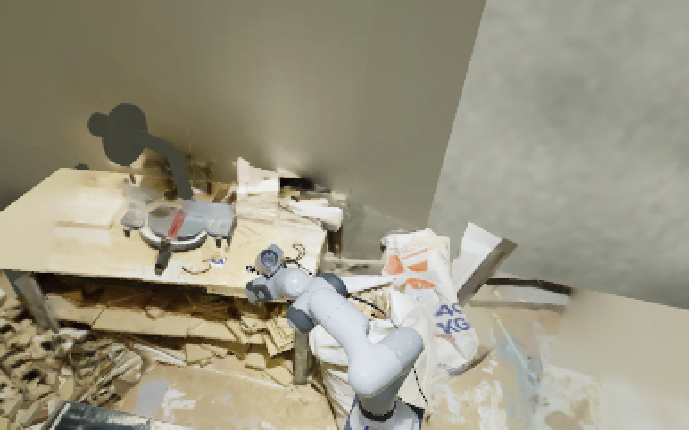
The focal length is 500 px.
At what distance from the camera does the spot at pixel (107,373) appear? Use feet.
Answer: 8.2
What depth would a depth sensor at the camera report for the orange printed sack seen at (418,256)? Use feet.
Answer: 8.6
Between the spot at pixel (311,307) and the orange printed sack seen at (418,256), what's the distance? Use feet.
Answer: 4.1
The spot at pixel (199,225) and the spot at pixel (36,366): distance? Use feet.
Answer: 3.2
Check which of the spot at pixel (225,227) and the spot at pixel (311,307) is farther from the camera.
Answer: spot at pixel (225,227)
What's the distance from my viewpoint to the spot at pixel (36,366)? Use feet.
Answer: 7.7
